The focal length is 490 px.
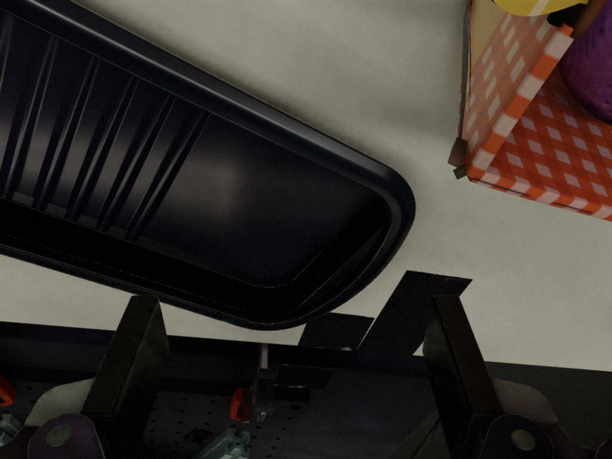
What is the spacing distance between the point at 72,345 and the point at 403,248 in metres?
0.269

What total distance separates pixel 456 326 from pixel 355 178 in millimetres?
120

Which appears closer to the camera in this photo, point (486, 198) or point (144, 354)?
point (144, 354)

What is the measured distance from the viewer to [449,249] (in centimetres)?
31.7

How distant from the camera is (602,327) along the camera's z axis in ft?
1.295

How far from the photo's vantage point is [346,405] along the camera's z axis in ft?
1.594

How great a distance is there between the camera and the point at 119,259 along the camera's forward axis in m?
0.285

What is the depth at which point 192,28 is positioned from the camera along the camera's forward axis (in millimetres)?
207

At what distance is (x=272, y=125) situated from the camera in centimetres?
20.7

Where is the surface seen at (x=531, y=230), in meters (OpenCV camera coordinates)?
(0.142, 0.001, 0.307)

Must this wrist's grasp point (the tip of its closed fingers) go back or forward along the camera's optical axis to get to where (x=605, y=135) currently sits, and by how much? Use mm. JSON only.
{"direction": "forward", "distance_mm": 35}

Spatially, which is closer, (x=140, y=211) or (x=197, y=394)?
(x=140, y=211)

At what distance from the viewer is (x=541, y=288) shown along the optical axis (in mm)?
353

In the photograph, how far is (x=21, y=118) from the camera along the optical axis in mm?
231

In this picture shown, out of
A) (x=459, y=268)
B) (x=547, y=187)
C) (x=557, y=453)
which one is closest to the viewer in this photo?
(x=557, y=453)

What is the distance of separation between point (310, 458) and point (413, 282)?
351 millimetres

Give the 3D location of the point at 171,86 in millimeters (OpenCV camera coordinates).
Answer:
(-53, -56, 192)

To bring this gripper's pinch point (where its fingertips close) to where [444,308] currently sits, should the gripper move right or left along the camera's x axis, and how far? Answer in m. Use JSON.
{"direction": "right", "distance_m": 0.038}

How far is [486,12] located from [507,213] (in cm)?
14.8

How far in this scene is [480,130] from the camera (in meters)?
0.139

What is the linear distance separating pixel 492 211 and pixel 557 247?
0.063 m

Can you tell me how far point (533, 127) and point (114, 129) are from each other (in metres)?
0.185

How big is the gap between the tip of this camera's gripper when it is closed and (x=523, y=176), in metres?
0.078

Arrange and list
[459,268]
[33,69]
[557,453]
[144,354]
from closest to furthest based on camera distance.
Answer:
[557,453] < [144,354] < [33,69] < [459,268]

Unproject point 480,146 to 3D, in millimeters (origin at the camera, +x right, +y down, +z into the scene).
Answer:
(48, -23, 136)

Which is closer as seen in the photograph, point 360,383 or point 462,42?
point 462,42

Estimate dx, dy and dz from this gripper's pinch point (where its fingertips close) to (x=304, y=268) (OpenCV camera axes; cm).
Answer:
(0.2, 0.4, 17.7)
